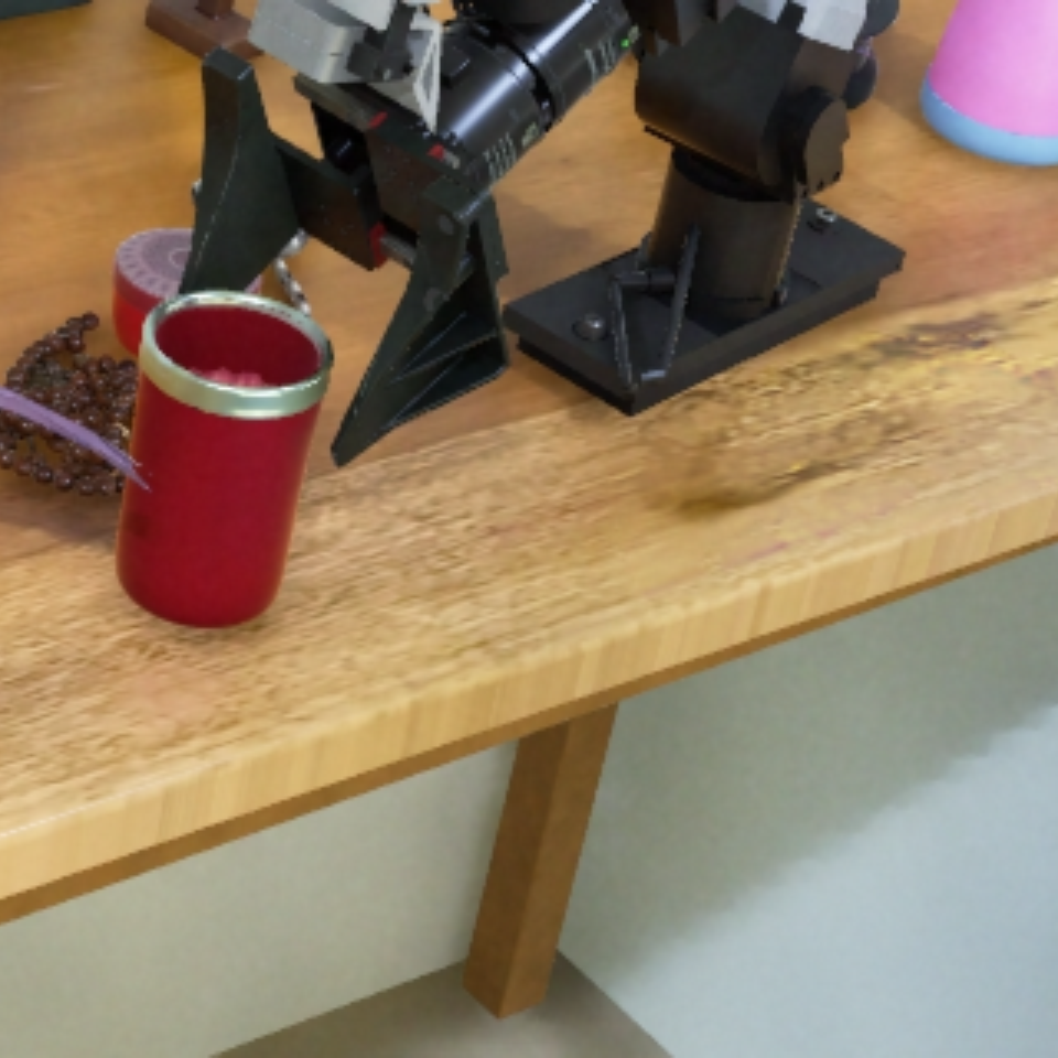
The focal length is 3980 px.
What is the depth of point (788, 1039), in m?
2.697
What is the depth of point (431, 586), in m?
1.607
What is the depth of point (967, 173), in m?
1.993
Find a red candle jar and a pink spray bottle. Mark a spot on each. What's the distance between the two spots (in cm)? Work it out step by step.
Red candle jar: pixel (236, 454), depth ≈ 150.3 cm
Pink spray bottle: pixel (1006, 57), depth ≈ 198.0 cm
Difference in the image plane ≈ 42.0 cm
Depth difference = 198.0 − 150.3 = 47.7 cm
Distance = √(difference in the image plane² + depth difference²) = √(42.0² + 47.7²) = 63.6 cm
